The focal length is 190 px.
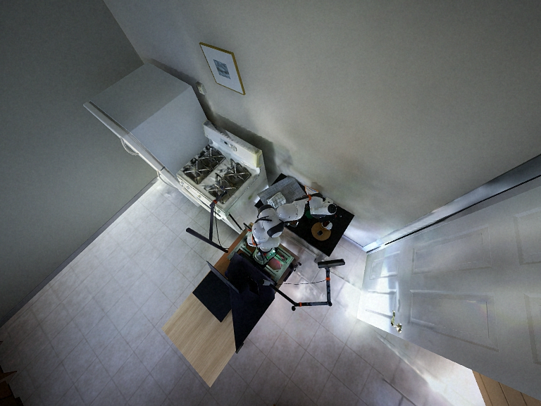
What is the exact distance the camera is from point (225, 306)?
1613 millimetres

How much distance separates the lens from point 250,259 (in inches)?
67.11

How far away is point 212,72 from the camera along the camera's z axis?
4.937 ft

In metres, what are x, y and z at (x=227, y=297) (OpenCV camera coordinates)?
(-0.376, 0.831, 1.644)

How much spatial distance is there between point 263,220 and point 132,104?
162.5cm

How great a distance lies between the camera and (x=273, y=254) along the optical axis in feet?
5.629

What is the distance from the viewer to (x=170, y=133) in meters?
1.791

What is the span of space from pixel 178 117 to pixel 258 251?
4.814 feet

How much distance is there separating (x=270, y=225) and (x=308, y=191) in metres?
0.909

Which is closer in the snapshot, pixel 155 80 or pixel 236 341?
pixel 236 341

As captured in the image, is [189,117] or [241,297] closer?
[241,297]

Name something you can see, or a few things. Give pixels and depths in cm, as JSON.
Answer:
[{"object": "gray woven placemat", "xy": [295, 192], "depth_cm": 201.2}]

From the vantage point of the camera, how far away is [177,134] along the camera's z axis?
6.112 ft

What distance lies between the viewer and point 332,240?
5.826ft

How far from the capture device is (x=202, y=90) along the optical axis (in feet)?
5.808

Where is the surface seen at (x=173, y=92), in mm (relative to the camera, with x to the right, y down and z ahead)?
(-873, -994, 1678)

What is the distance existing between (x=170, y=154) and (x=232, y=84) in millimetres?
965

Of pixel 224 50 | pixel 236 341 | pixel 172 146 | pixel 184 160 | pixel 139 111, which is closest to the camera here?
pixel 224 50
